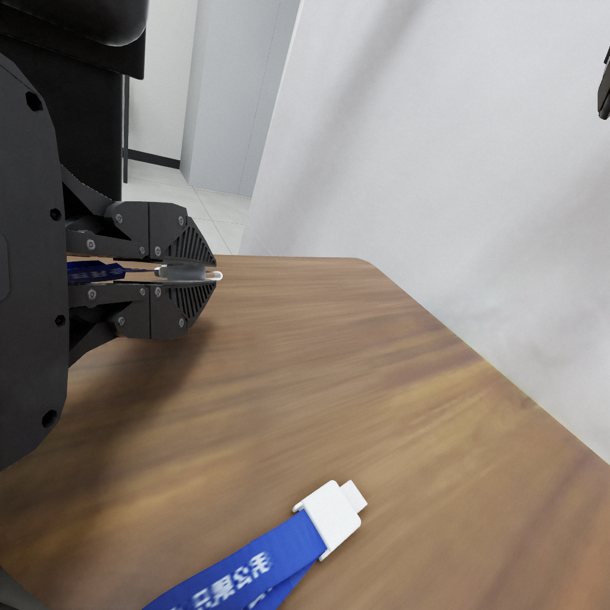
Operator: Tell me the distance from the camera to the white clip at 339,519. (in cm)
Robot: approx. 15.4 centimetres
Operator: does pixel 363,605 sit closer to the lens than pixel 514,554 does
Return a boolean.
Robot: true
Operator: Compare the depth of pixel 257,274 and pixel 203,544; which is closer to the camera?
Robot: pixel 203,544
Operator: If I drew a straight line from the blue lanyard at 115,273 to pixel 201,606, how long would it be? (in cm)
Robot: approx. 16.8 centimetres
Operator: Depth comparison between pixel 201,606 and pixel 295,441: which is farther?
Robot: pixel 295,441
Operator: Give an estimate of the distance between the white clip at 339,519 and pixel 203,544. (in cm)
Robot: approx. 6.6 centimetres
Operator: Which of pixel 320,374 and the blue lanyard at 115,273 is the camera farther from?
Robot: pixel 320,374
